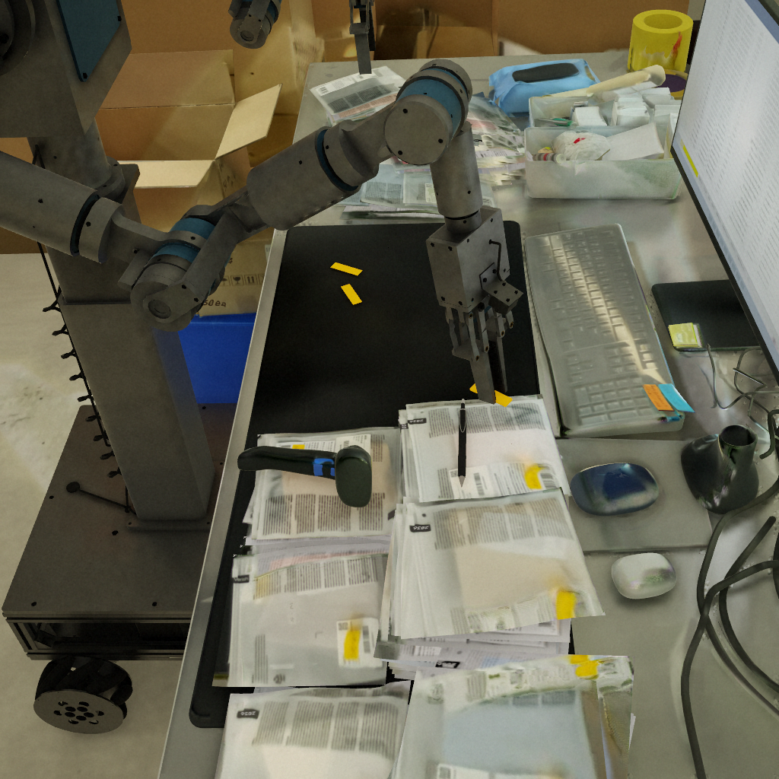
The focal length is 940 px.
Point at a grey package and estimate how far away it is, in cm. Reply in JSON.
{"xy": [364, 90], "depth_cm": 184.4}
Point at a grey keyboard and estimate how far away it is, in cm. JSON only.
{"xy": [599, 371], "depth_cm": 126.9}
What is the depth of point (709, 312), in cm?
137.4
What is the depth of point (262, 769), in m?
0.887
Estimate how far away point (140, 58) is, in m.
2.023
